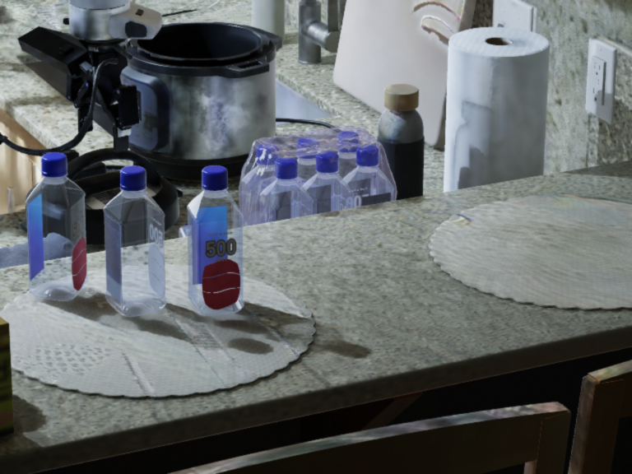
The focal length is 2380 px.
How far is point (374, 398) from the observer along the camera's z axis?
2.744 metres

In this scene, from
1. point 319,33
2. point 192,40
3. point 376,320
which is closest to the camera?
point 376,320

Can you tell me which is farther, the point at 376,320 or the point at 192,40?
the point at 192,40

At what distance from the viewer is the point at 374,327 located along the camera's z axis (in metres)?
2.868

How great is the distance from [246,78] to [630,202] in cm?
66.3

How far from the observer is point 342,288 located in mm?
2980

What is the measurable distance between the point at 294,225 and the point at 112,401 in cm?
57.6

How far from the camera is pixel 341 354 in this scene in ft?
9.178

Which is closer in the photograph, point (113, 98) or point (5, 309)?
point (5, 309)

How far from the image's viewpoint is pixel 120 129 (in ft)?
11.173

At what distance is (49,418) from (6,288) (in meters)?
0.375

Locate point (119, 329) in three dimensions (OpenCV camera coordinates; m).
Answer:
(-0.235, 0.111, 2.848)

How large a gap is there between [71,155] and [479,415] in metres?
1.239

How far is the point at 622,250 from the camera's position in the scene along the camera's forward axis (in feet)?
10.146

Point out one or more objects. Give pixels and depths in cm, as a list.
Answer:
- round woven mat (583,263): 305.0 cm
- faucet (310,11): 416.9 cm
- white paper towel roll (510,128): 336.9 cm
- clear water bottle (204,242): 284.2 cm

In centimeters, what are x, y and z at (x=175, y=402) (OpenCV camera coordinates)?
(-15.8, 18.7, 267.3)

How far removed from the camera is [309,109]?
4.067 meters

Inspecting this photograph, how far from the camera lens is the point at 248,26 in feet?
12.366
